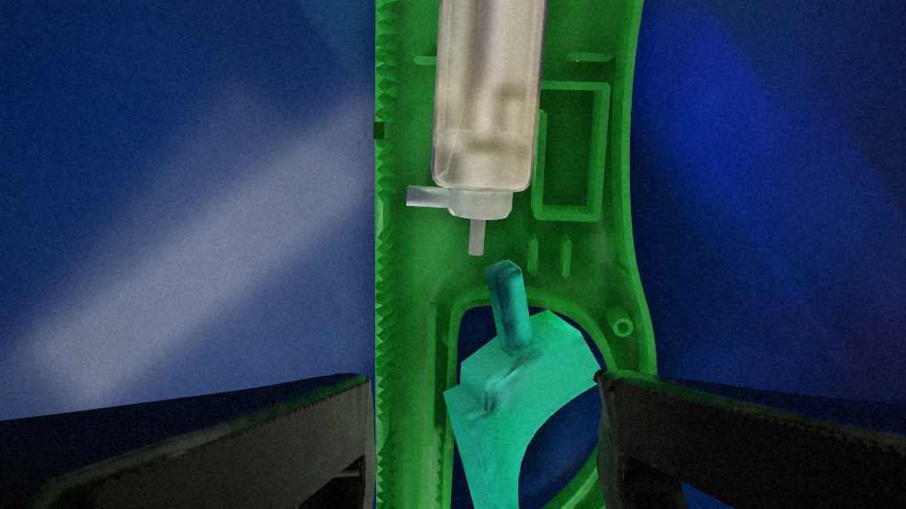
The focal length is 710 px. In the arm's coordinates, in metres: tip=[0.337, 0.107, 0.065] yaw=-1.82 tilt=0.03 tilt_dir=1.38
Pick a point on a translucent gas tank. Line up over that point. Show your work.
Translucent gas tank: pixel (484, 99)
Going straight down, the gripper lands at: (486, 401)
Offset right in the picture ≈ 0.000 m
Offset up in the picture ≈ 0.041 m
Picture right, in the arm's axes = (cos(yaw), sin(yaw)) = (cos(-1.82), sin(-1.82)) = (-0.247, -0.969)
Picture up, in the arm's axes = (-sin(yaw), cos(yaw)) = (0.969, -0.247)
Move = offset right × picture right + offset up × picture up = 0.000 × (-0.247, -0.969) + 0.041 × (0.969, -0.247) = (0.040, -0.010) m
New position = tip + move = (0.337, 0.107) + (0.040, -0.010) = (0.377, 0.097) m
Length of the move = √(0.040² + (-0.010)²) = 0.041 m
Already lined up (within 0.02 m)? 0.041 ≥ 0.02, so no
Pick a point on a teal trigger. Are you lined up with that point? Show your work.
Teal trigger: pixel (496, 440)
Going straight down, the gripper lands at: (486, 401)
Offset right in the picture ≈ 0.002 m
Offset up in the picture ≈ -0.007 m
Picture right, in the arm's axes = (cos(yaw), sin(yaw)) = (cos(-1.82), sin(-1.82)) = (-0.247, -0.969)
Picture up, in the arm's axes = (-sin(yaw), cos(yaw)) = (0.969, -0.247)
Move = offset right × picture right + offset up × picture up = 0.002 × (-0.247, -0.969) + (-0.007) × (0.969, -0.247) = (-0.007, 0.000) m
New position = tip + move = (0.337, 0.107) + (-0.007, 0.000) = (0.330, 0.107) m
Length of the move = √((-0.007)² + 0.000²) = 0.007 m
Lined up (within 0.02 m)? 0.007 < 0.02, so yes
